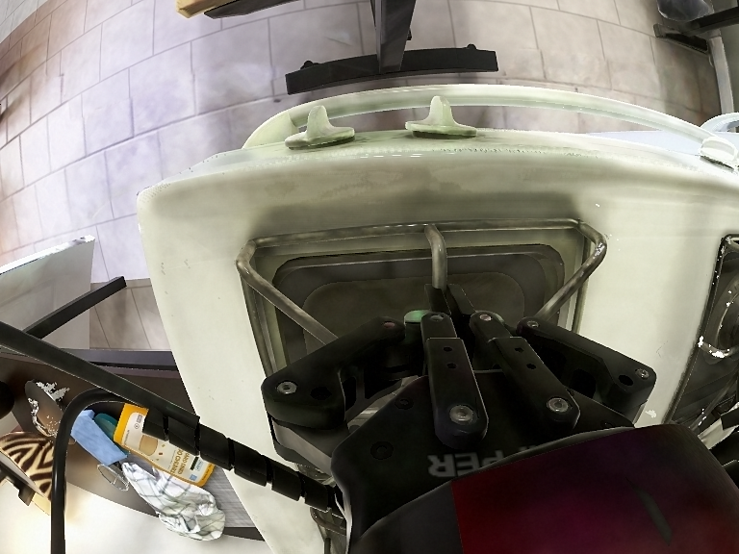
From where the picture was taken, the checked towel at pixel (x=191, y=519) is about 49.9 centimeters away.
Along the camera's viewing axis, the grate at pixel (x=316, y=329) is 16.5 centimeters out.
The distance from the camera to the stove at pixel (x=389, y=96) comes out to 27.7 centimeters.
